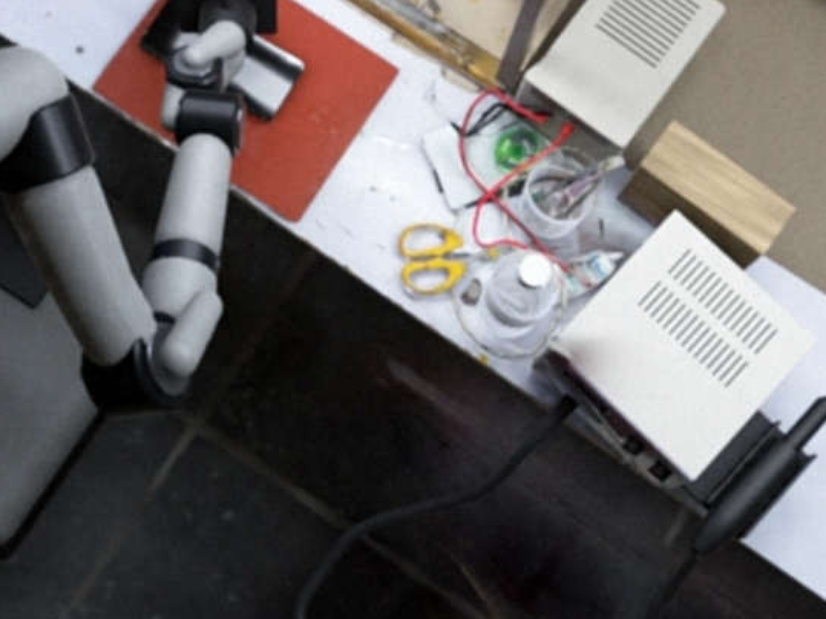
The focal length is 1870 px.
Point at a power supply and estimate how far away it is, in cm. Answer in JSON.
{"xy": [647, 29], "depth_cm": 192.2}
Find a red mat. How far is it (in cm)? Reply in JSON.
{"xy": [345, 83], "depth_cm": 203.7}
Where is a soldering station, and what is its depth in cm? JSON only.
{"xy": [681, 348], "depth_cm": 181.7}
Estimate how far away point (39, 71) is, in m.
1.550
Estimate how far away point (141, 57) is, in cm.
203.6
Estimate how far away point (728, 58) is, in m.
2.065
